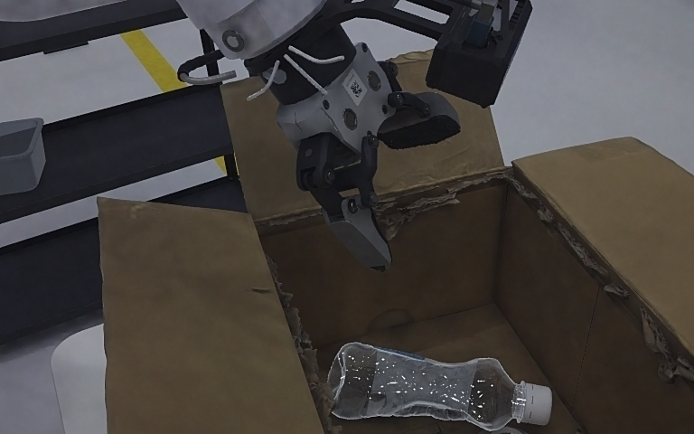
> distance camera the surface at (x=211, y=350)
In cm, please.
42.5 centimeters
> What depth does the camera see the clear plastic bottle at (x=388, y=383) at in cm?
56.2 centimeters
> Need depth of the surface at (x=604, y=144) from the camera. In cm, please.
63.1 centimeters
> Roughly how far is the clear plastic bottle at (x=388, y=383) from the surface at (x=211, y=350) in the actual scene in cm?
18.4 centimeters
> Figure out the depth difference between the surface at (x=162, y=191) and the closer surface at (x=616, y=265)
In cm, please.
175.8 centimeters
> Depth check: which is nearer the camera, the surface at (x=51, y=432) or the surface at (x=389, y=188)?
The surface at (x=389, y=188)
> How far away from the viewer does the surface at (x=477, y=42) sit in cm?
36.4 centimeters
